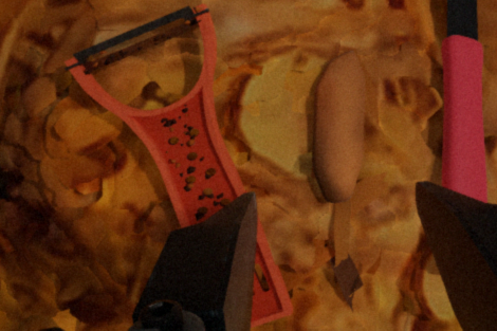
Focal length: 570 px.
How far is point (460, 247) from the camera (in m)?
0.100
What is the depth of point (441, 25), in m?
0.246
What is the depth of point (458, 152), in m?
0.220
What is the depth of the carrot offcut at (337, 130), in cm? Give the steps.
True span ~ 5.5 cm
Edge pixels: (335, 202), (341, 55)
Span in pixels = sqrt((341 - 335)**2 + (202 - 55)**2) = 147 px
Depth = focal length * true span / span in pixels = 570 * 5.5 / 147 = 21.3 cm
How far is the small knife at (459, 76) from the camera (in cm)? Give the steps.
True span ~ 1.6 cm
Edge pixels: (443, 76), (482, 76)
Span in pixels = 482 - 443 = 39 px
Depth = focal length * true span / span in pixels = 570 * 1.6 / 39 = 23.4 cm
